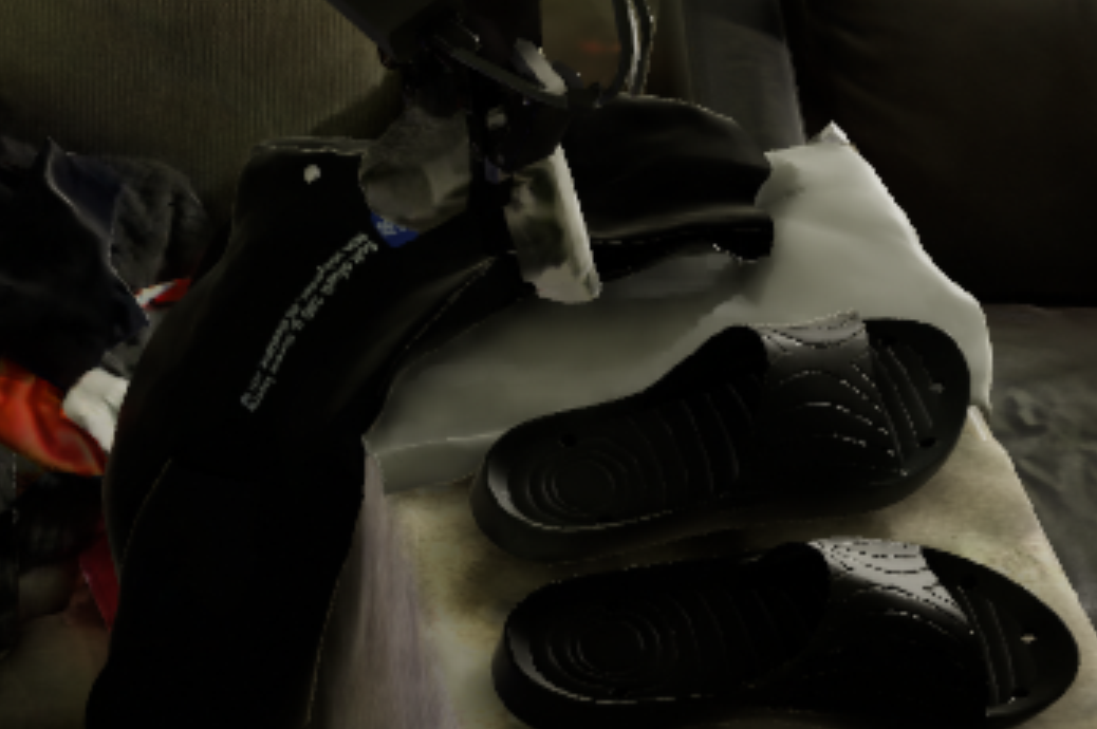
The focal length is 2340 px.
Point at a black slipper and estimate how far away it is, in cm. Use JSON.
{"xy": [733, 407], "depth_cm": 132.6}
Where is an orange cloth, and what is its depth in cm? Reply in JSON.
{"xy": [58, 442], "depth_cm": 188.1}
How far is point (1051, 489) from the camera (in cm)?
219.5
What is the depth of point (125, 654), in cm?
142.7
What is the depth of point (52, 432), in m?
1.880
